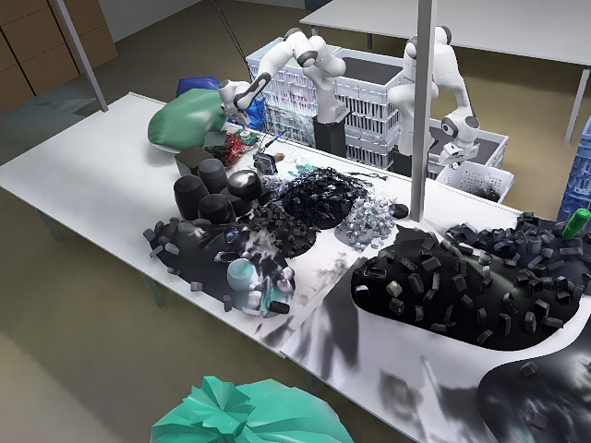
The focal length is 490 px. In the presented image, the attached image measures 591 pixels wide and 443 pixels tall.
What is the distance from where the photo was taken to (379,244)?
7.218ft

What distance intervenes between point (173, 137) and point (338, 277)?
1354 millimetres

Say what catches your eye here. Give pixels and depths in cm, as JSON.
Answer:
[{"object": "pale teal cylinder", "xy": [238, 269], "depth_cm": 207.8}, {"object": "black cylinders", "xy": [193, 200], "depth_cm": 243.4}]

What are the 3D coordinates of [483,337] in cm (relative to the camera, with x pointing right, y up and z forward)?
(66.9, -41.2, 175.4)

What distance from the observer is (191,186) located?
241.5 cm

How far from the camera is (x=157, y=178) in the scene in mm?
2848

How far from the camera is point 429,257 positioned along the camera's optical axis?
2.020 meters

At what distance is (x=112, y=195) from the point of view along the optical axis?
278.1cm

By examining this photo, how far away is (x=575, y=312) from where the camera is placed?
182.5 centimetres

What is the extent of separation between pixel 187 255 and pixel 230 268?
0.853 feet

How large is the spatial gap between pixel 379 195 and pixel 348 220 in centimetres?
31.1

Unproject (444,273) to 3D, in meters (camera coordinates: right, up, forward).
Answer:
(0.585, -0.205, 1.934)

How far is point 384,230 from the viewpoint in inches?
88.18

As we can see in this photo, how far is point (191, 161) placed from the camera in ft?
8.811

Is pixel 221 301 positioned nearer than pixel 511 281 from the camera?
No

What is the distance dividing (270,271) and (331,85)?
1.344 meters

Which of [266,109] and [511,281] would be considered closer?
[511,281]

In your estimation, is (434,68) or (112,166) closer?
(434,68)
